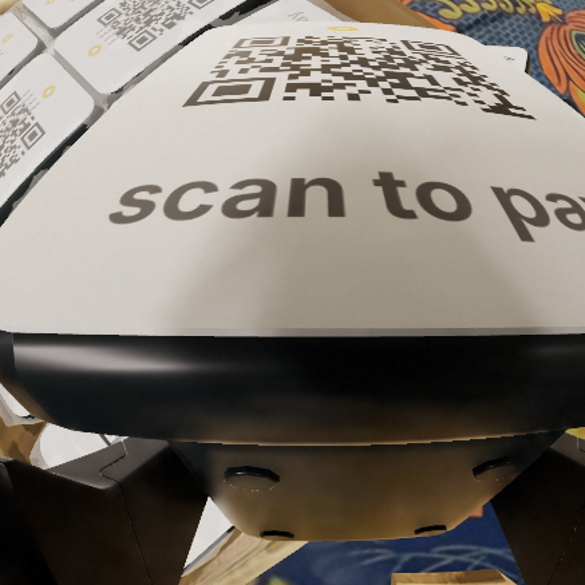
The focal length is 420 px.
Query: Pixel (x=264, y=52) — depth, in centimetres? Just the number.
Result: 9.3
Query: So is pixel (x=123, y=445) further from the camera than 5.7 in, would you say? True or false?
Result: false
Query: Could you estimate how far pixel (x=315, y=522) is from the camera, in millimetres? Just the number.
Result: 72
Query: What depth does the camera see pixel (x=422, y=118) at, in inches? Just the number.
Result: 2.3
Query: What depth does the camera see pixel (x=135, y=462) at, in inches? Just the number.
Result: 2.5
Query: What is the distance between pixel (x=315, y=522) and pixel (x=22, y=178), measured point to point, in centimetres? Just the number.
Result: 23.8
